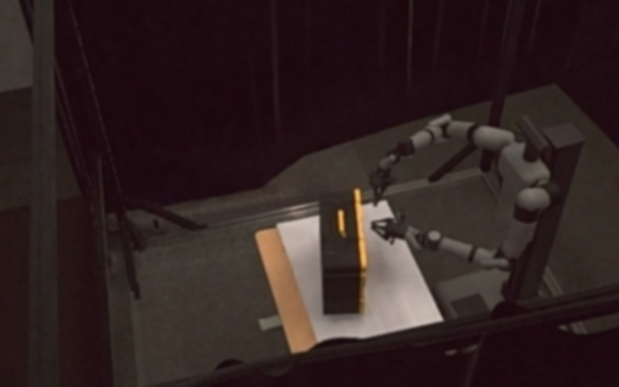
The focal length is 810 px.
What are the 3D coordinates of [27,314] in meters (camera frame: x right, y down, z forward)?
(-1.077, 0.463, 3.099)

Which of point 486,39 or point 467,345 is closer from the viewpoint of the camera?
point 467,345

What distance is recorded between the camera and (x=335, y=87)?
443.2 cm

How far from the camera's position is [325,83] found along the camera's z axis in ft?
14.40

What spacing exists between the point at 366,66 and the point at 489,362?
3.19 metres

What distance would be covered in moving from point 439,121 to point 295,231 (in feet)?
2.50

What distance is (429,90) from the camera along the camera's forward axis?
472.7cm

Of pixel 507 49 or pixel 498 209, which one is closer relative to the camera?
pixel 498 209

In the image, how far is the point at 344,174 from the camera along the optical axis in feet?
14.97

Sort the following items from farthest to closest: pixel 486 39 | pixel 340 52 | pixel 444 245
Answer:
pixel 486 39
pixel 340 52
pixel 444 245

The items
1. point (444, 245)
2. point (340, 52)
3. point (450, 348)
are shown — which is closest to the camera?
point (450, 348)

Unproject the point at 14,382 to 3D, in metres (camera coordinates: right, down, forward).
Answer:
(-1.053, 0.675, 2.898)

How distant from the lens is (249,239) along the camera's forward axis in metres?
4.25

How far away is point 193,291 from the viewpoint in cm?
402.0

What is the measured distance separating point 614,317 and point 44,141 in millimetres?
2903

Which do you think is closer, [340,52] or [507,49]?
[507,49]

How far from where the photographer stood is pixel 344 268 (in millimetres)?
2901

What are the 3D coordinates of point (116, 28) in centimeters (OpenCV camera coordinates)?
(-87.3, -74.7, 363.4)

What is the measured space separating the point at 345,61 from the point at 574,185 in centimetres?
145.5

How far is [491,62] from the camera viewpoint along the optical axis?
476.8 cm

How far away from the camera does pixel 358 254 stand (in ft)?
9.61

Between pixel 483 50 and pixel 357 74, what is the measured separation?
32.47 inches

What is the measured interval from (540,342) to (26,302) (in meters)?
2.38
